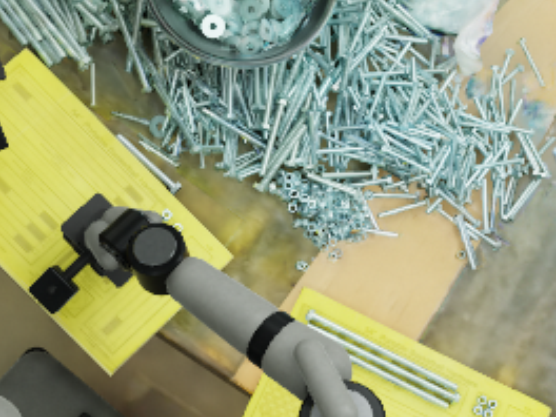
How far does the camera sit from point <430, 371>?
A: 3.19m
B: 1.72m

B

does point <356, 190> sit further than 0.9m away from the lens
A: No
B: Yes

B

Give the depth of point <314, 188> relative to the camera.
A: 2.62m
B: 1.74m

B

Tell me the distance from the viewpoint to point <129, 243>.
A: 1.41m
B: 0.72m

A

